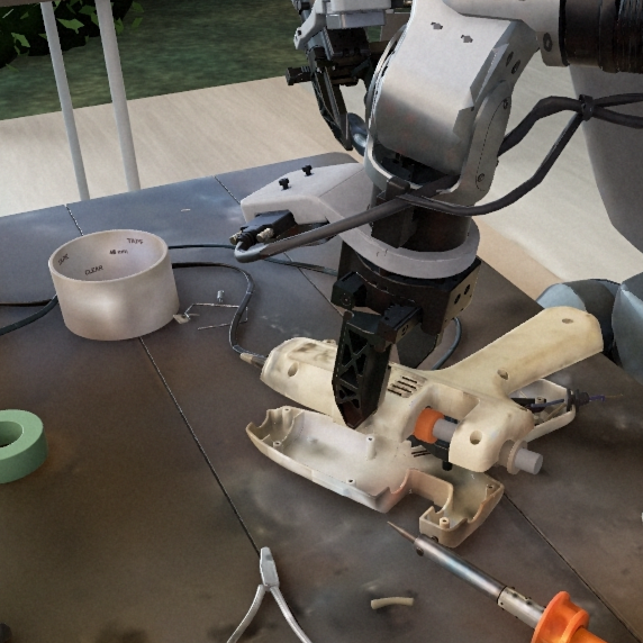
I'd like to know the width of the white tape roll at column 105, row 292.
1) 11.9 centimeters 2) 8.4 centimeters 3) 16.9 centimeters
2
